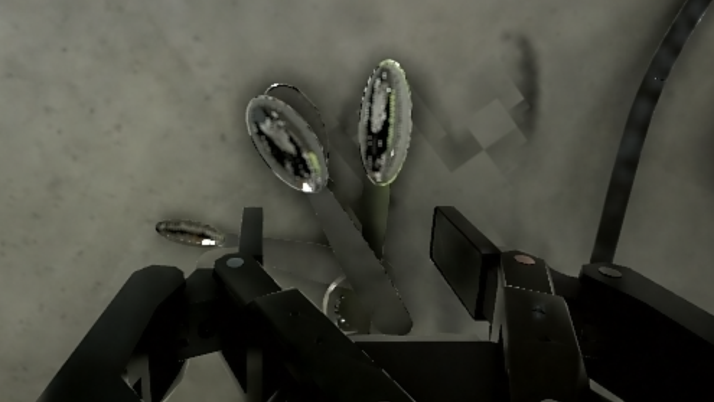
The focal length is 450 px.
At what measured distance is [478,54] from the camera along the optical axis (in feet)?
0.607

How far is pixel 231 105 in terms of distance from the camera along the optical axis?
0.173 metres

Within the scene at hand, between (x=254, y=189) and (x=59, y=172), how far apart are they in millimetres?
84

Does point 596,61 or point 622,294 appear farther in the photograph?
point 596,61

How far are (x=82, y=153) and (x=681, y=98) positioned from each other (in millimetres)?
250

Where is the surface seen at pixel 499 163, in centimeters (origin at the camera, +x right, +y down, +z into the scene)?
(5.5, -2.0, 20.7)

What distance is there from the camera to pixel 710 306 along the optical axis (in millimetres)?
259

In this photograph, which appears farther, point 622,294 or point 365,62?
point 365,62

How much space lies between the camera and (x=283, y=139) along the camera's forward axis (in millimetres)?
179

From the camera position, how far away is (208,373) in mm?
226

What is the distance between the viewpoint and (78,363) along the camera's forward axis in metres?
0.078

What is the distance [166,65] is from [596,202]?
194mm

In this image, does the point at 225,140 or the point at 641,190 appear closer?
the point at 225,140

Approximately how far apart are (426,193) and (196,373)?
14.2cm

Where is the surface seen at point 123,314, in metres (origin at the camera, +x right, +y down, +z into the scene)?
(-0.051, 0.023, 0.091)

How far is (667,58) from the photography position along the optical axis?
0.184 metres

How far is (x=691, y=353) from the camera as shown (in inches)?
4.42
